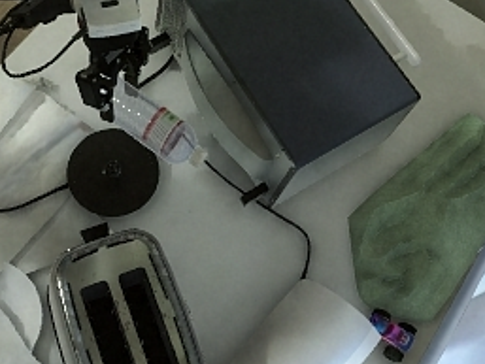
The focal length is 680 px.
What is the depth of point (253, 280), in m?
1.02
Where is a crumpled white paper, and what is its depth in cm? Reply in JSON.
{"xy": [23, 134], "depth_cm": 106.3}
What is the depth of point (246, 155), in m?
0.98
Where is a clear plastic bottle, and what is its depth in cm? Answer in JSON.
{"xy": [168, 134], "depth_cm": 93.0}
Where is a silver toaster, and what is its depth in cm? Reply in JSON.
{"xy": [102, 340], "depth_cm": 91.4}
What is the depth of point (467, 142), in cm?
108.8
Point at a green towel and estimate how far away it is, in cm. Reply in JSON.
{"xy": [404, 270], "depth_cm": 103.3}
